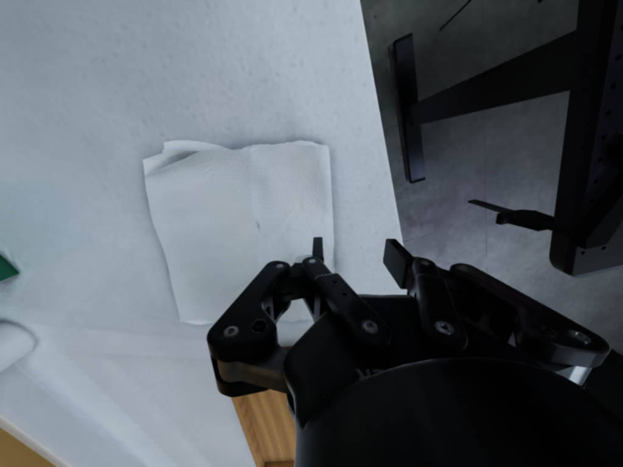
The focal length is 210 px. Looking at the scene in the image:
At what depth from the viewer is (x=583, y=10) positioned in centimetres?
25.7

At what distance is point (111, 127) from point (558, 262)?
2.200 feet

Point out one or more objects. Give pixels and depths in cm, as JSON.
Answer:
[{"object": "wooden tray", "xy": [244, 416], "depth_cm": 34.3}]

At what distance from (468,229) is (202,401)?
1.338 m

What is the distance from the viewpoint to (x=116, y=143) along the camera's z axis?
0.213m

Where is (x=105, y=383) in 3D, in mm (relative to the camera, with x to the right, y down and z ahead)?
(-338, 247, 348)

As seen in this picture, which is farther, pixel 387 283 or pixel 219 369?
pixel 387 283

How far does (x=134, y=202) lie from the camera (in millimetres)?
235

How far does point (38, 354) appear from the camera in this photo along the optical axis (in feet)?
1.063

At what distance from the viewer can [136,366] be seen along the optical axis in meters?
0.332

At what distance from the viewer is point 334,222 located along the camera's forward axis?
0.242 metres

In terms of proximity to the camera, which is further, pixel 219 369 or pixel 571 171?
pixel 571 171

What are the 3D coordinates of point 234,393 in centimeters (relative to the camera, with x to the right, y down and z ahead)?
(-2.8, 5.8, 7.7)

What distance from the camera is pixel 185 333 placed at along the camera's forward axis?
1.003 feet

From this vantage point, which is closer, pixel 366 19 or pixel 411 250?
pixel 366 19

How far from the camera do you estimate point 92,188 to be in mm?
230

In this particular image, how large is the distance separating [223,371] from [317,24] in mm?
249

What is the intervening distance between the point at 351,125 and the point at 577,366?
0.207 m
